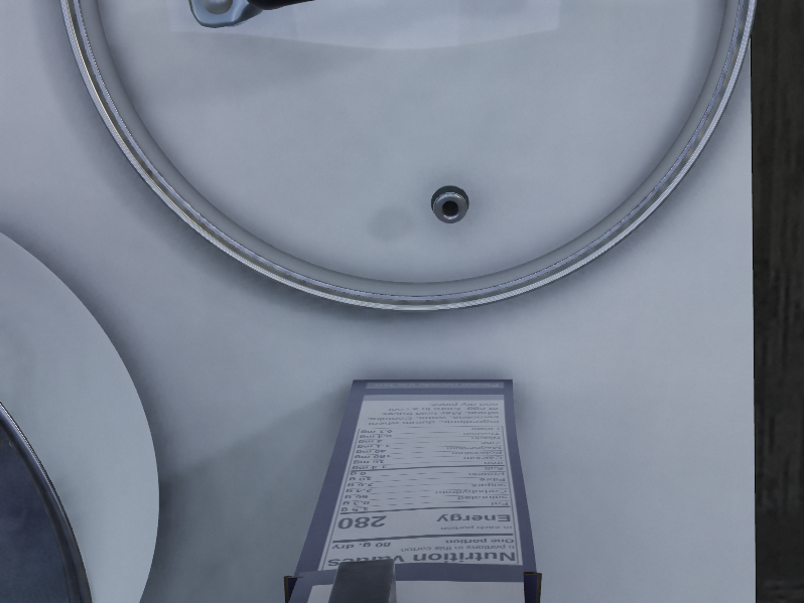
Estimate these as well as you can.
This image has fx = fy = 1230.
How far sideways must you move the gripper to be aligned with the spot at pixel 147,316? 12.1cm left.
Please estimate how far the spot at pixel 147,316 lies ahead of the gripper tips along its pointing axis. 16.7cm along the approach axis.
